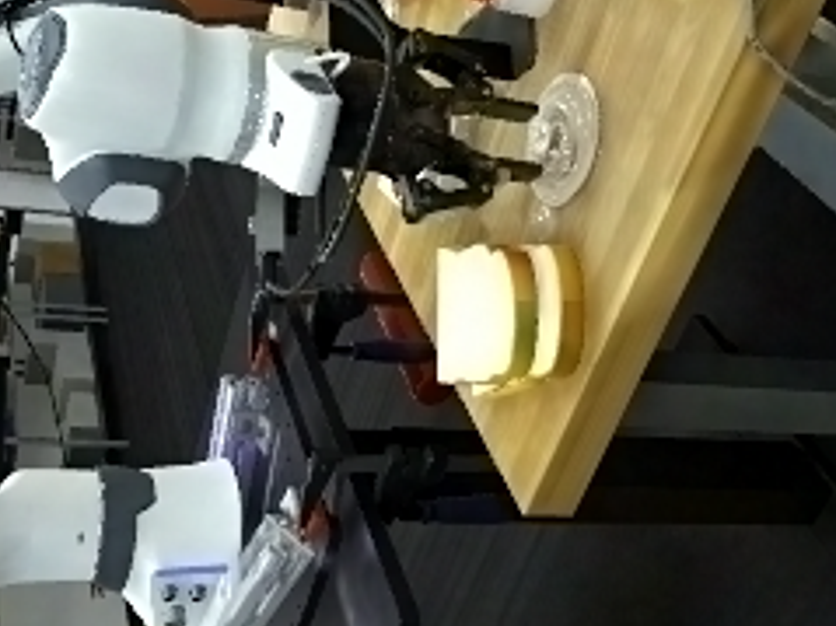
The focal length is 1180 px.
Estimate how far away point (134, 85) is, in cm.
70.8
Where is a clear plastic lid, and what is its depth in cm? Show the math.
Pixel: (575, 124)
Endpoints: (563, 73), (563, 209)
Span in the image = 209 − 73 = 136 px
True span ≈ 9.9 cm
Distance from the camera = focal length × true span / span in the image = 1180 × 9.9 / 136 = 85.9 cm
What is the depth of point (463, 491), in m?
1.275
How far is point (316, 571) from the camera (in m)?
1.119
